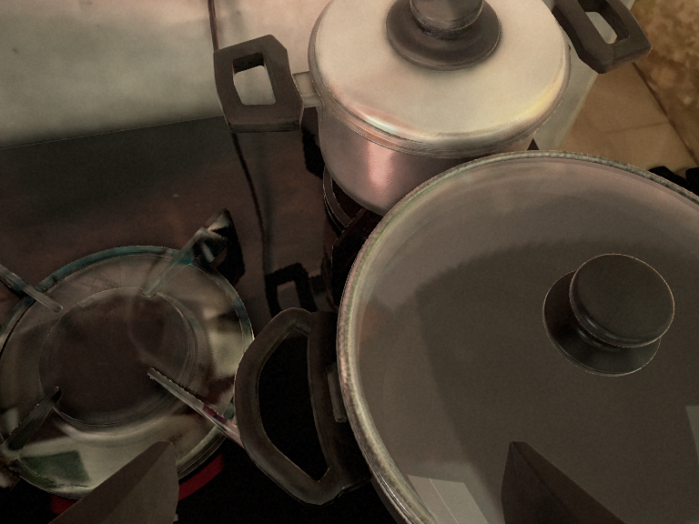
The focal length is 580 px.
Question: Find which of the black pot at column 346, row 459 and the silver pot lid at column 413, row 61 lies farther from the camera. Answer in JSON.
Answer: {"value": "silver pot lid"}

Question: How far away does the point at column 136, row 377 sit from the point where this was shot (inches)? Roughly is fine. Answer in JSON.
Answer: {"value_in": 16}

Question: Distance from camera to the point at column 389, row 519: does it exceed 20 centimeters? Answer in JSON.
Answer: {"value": true}

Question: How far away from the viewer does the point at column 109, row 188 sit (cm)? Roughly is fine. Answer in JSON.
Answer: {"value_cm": 51}

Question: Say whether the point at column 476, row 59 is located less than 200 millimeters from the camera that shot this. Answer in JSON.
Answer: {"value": false}

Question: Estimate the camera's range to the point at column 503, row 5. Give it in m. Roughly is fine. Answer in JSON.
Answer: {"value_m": 0.38}

